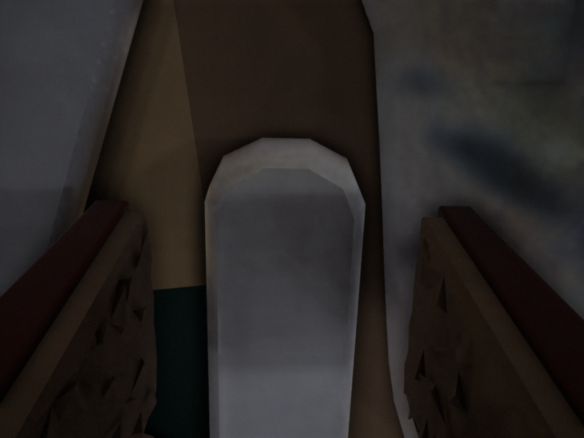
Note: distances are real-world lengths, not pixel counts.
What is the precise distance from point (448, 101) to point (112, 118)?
0.04 meters

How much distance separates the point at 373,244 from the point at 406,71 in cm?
2.4

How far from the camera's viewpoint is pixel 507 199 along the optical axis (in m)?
0.07

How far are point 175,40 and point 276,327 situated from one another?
3.7cm

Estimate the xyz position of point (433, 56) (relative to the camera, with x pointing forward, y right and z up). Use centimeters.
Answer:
(6.9, 1.5, 1.8)

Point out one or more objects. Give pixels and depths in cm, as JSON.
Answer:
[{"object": "white oblong block", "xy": [299, 355], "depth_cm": 8.1}]

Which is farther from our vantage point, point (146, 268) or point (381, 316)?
point (381, 316)

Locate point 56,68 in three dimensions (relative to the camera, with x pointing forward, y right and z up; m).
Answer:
(0.067, -0.025, 0.016)

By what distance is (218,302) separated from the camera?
78 mm

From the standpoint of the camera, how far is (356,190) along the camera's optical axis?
75 millimetres

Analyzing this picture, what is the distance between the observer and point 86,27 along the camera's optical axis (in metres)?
0.07

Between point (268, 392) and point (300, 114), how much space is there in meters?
0.04

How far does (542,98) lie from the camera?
63 mm

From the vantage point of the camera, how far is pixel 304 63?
76mm

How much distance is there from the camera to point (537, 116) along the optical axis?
0.06 meters

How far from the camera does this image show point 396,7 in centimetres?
7.0

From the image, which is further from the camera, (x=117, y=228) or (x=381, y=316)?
(x=381, y=316)
